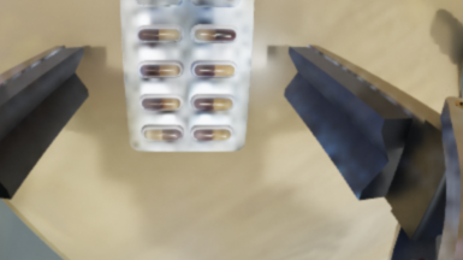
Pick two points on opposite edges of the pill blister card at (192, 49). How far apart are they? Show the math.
Physical span ≈ 6.0 cm
Edges: (122, 49), (252, 49)
Span in pixels = 252 - 122 = 130 px
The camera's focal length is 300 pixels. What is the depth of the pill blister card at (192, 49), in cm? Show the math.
Distance from the camera = focal length * physical span / span in pixels = 300 * 6.0 / 130 = 13.8 cm
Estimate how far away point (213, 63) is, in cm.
13.7
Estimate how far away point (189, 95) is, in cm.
14.5
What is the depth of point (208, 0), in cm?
12.6
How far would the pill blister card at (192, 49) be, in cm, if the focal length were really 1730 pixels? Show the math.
Distance from the camera = focal length * physical span / span in pixels = 1730 * 6.0 / 130 = 79.8 cm
